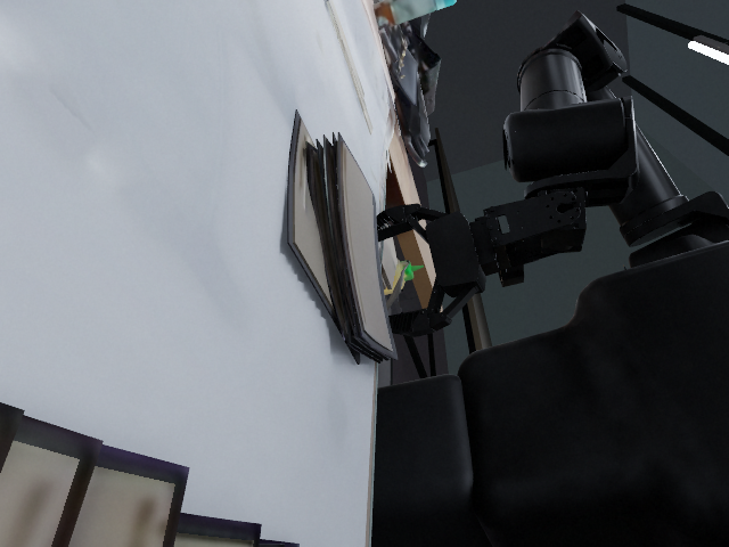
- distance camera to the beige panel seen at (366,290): 47.1 centimeters.
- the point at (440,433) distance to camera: 56.8 centimeters.
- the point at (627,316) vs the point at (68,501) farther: The point at (627,316).
